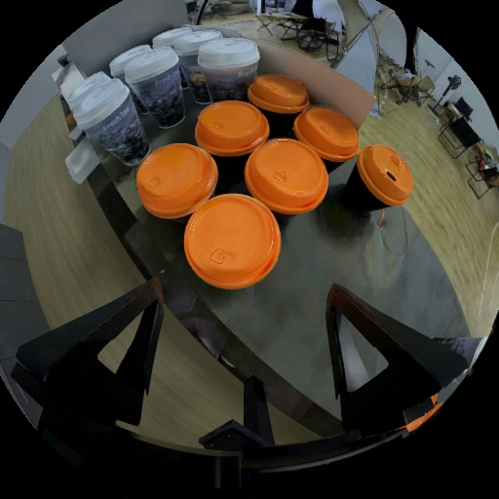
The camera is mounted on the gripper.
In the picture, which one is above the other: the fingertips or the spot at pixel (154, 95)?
the spot at pixel (154, 95)
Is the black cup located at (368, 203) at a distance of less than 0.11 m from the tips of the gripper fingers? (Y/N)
N
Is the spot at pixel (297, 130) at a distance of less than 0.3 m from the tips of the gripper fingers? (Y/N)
Y
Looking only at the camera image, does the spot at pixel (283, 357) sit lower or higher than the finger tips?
lower
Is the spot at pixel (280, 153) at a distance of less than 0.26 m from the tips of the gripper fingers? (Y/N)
Y
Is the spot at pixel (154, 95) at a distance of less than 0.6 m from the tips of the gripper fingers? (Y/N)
Y
